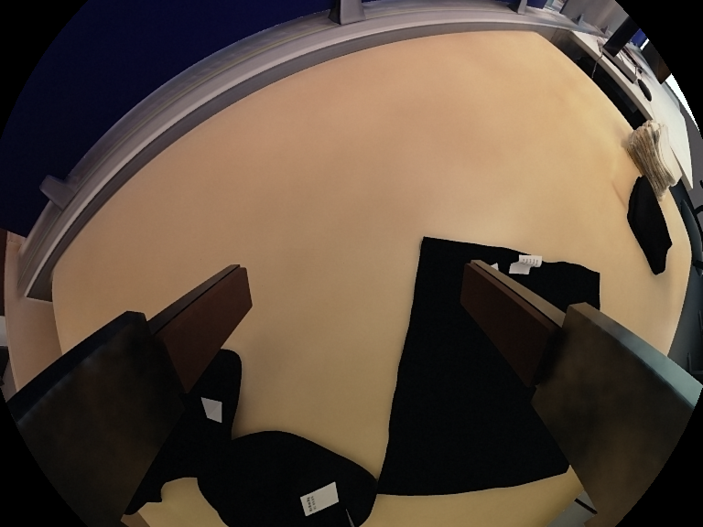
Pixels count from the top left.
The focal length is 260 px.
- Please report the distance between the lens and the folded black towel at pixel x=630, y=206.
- Roughly 28.4 cm.
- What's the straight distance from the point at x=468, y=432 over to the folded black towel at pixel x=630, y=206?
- I'd say 52.8 cm.
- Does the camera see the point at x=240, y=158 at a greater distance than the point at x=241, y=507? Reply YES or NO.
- YES.
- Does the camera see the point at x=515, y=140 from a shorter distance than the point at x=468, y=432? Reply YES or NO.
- NO.
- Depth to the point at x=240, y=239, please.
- Approximately 28.0 cm.
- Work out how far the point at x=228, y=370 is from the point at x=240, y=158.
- The distance is about 26.6 cm.
